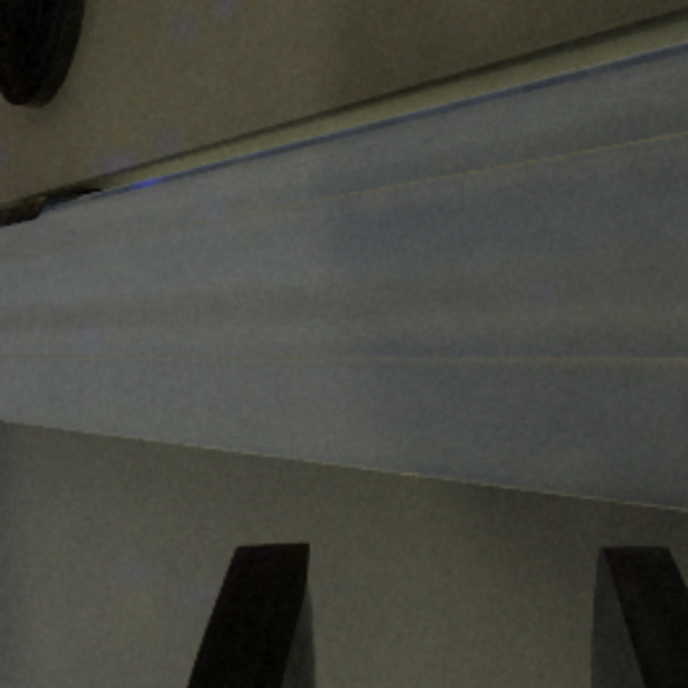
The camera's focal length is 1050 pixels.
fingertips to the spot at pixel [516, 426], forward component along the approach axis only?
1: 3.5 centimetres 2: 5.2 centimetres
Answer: 2
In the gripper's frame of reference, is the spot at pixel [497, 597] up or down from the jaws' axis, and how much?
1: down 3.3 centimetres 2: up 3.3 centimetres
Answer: 1
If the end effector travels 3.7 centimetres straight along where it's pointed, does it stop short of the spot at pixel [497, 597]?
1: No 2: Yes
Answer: 2
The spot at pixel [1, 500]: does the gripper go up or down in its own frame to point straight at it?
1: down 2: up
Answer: 1
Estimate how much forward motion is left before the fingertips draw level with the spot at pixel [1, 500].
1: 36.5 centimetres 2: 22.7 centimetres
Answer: 2
